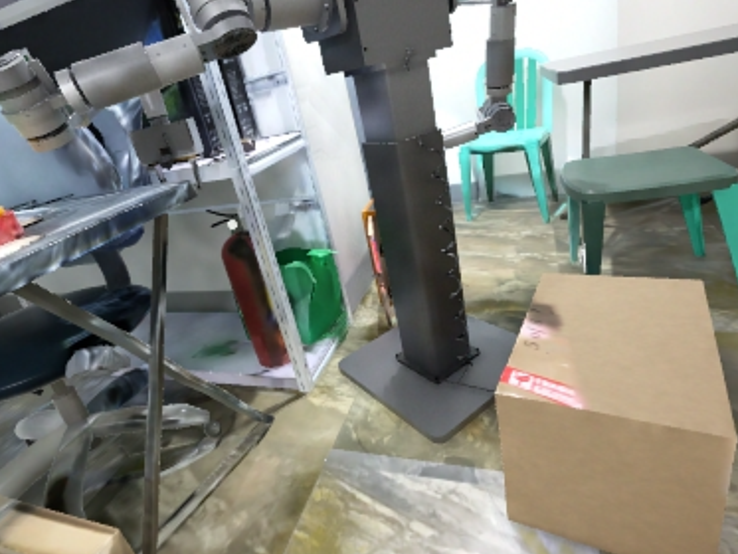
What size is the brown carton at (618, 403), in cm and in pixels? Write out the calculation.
Physical size ≈ 56.5 cm
Edge pixels: (594, 547), (640, 277)
Size in the image = √((640 − 594)² + (547 − 277)²) = 274 px
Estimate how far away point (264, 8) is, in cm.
85.1
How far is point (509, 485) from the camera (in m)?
0.873
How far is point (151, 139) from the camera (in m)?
1.071
